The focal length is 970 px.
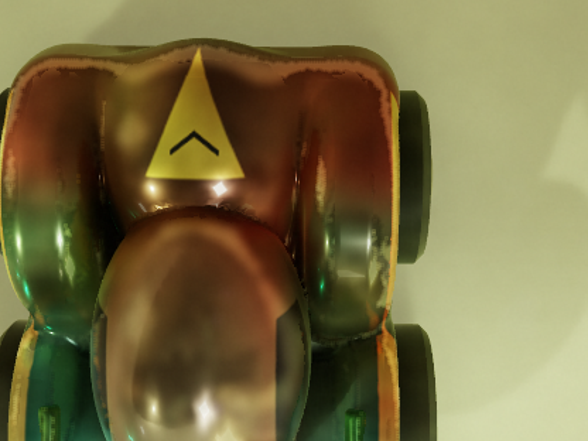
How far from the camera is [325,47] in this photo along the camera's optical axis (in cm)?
13.2

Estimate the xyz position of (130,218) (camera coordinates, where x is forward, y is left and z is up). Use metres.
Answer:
(0.124, 0.021, 0.000)

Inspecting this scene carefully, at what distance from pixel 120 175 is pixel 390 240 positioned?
0.114 feet

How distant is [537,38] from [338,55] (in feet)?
0.118

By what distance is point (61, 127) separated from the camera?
0.121 meters

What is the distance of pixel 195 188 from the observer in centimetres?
11.9

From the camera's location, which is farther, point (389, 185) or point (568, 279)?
point (568, 279)

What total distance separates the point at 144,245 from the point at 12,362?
3.7 centimetres

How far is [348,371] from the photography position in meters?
0.133

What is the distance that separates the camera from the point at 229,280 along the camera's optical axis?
11.4cm

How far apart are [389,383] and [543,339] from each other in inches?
1.65

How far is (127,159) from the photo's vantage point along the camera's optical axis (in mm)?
120

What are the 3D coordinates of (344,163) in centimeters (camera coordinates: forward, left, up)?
(11.9, -0.6, 0.7)

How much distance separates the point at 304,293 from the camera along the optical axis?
13.0 centimetres

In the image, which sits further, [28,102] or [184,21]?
[184,21]

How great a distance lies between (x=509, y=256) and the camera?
157mm

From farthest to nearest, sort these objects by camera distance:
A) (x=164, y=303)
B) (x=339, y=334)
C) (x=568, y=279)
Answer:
(x=568, y=279)
(x=339, y=334)
(x=164, y=303)
